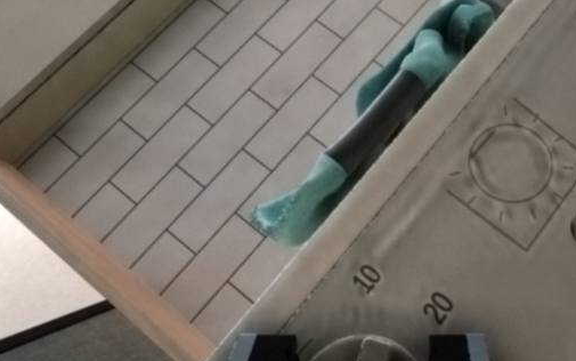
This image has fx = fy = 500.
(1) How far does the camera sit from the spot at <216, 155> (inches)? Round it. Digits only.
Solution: 19
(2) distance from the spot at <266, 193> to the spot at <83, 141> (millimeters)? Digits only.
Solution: 176
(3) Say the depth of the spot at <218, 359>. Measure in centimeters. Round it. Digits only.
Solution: 15
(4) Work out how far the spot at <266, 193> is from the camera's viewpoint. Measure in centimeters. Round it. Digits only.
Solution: 46
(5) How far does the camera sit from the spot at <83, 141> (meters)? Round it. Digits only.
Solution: 0.51
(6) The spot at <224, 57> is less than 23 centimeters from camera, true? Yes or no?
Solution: No
